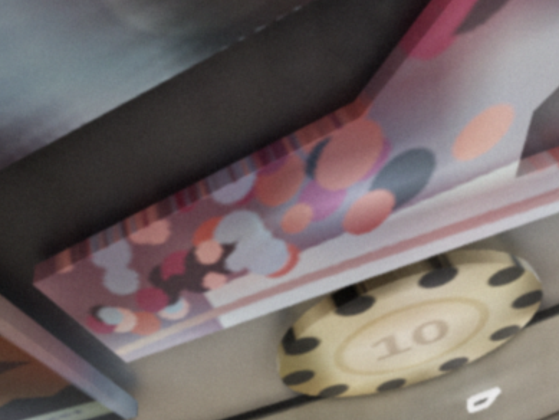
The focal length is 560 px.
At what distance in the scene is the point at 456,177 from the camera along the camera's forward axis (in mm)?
82

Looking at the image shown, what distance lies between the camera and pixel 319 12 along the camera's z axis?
0.194 feet

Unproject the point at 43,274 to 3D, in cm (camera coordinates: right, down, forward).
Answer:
(-3.0, 0.8, 8.4)

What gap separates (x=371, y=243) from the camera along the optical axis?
0.092m

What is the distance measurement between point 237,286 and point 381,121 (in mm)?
39

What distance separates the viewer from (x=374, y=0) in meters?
0.059

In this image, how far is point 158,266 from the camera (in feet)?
0.282

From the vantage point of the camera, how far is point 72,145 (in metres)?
0.070

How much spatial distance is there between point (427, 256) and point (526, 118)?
33 millimetres

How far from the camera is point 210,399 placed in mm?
138

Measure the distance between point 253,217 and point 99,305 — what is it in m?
0.028

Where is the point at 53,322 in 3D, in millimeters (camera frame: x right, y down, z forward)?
(-35, 17, 101)

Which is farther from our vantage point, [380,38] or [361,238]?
[361,238]

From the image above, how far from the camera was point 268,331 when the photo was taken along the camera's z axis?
116mm

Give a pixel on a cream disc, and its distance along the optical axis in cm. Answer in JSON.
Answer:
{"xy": [334, 348], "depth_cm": 11.9}
